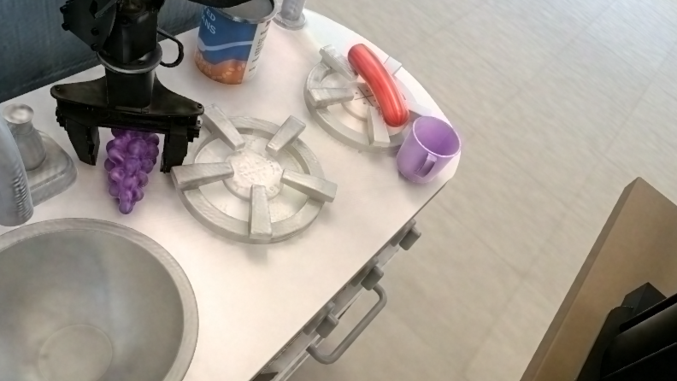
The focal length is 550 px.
the camera and the purple grapes near column 132, row 159 more than 0.2 metres apart? Return JSON.
Answer: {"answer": true}
Tell me how far into the scene the surface at column 9, row 149 sits, measured from the camera. [m] Round it. Return JSON.
Answer: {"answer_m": 0.26}
From the camera, how far is the sink bowl near column 64, row 360, in m? Round it. Return JSON.
Answer: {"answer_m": 0.39}
Can you tell me whether the surface at column 199, row 126 or the surface at column 228, row 95 is closer to the camera? Return JSON.
Answer: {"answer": "surface at column 199, row 126"}
So how much further back is the surface at column 139, row 316 than the surface at column 571, row 356, then, in m? Round it. Return JSON.
Answer: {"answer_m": 0.06}
What distance separates the surface at column 368, row 251 from the camera, in m? Round it. Return JSON.
Answer: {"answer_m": 0.47}
